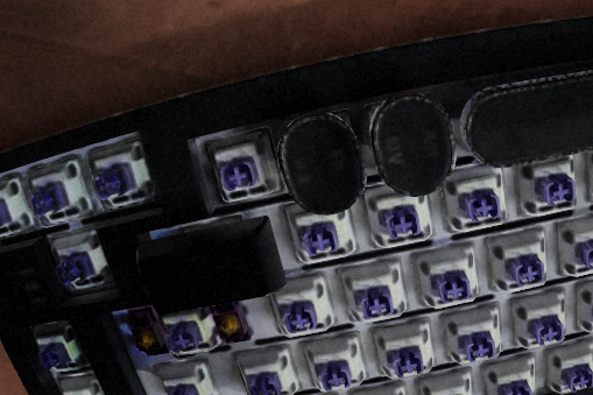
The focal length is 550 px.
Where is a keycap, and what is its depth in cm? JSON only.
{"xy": [422, 124], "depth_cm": 10.8}
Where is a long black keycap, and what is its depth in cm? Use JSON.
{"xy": [557, 111], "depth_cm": 10.6}
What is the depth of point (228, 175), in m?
0.123
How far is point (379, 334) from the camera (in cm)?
14.1
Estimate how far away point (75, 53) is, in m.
0.132
